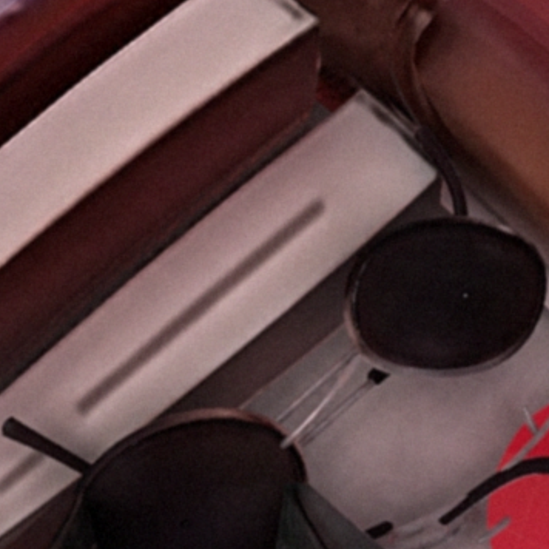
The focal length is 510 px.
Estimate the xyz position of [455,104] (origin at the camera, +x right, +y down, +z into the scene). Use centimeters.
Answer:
(4.5, -4.1, 11.4)

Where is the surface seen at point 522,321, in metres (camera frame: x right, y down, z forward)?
(0.054, 0.010, 0.101)

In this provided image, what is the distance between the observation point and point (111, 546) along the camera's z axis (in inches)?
3.18

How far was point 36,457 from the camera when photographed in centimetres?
9.8

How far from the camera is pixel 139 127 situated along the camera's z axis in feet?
0.287

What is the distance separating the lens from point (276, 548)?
8.6 centimetres

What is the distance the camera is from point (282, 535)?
82mm

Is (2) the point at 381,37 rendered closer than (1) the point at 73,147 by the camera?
No

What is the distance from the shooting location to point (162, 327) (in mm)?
106

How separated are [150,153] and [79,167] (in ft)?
0.044

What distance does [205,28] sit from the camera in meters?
0.092

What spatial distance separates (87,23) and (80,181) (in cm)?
3.8

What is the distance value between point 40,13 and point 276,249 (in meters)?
0.070

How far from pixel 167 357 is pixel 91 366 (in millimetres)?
17

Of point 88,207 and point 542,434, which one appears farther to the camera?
point 542,434

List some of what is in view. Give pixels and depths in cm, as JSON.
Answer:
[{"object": "red round sunglasses", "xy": [546, 466], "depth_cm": 10.8}, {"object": "folded fan", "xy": [159, 130], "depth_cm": 8.7}]

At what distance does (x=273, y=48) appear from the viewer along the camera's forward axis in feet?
0.294
